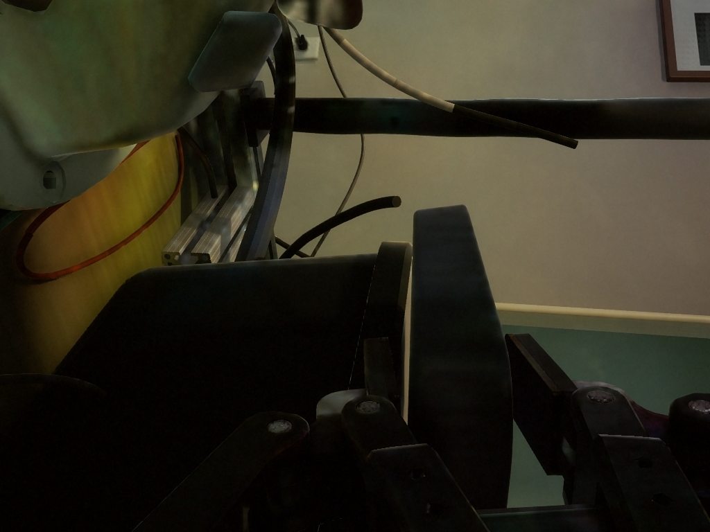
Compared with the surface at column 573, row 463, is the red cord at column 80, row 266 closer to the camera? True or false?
False.
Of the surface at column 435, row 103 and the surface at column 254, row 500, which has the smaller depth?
The surface at column 254, row 500.
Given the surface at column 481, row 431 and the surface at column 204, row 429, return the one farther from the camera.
The surface at column 204, row 429.
